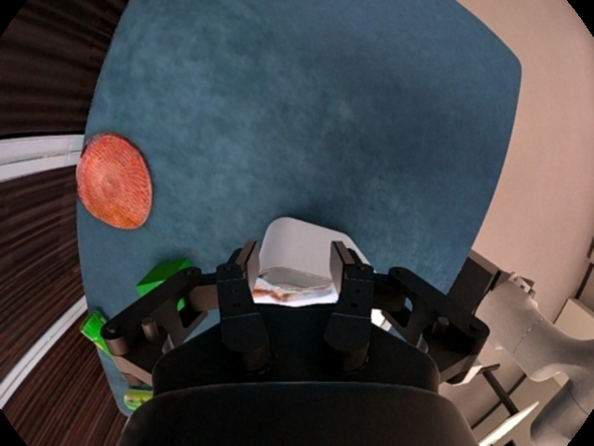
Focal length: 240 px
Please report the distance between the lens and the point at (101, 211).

31.6 centimetres

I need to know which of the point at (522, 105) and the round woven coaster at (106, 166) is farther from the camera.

the point at (522, 105)

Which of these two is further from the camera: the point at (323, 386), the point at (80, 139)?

the point at (80, 139)

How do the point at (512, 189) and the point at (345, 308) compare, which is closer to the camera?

the point at (345, 308)

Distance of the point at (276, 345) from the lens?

6.4 centimetres

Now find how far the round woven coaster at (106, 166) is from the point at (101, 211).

7.8 centimetres

